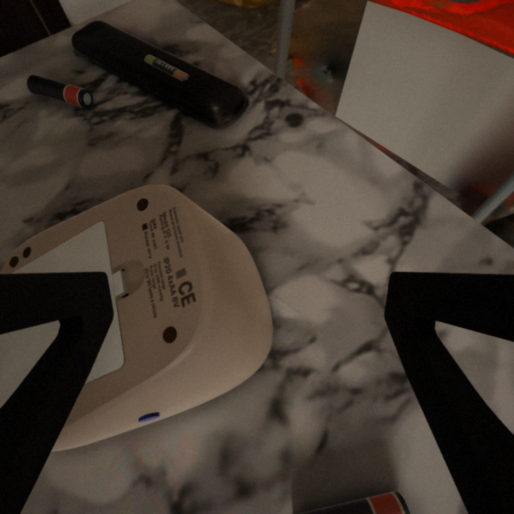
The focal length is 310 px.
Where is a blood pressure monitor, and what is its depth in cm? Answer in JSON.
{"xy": [200, 353], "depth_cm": 11.4}
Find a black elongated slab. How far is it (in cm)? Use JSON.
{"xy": [148, 67], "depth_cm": 25.0}
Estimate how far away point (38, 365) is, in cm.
6.8
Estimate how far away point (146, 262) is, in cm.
12.7
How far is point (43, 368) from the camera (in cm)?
6.7
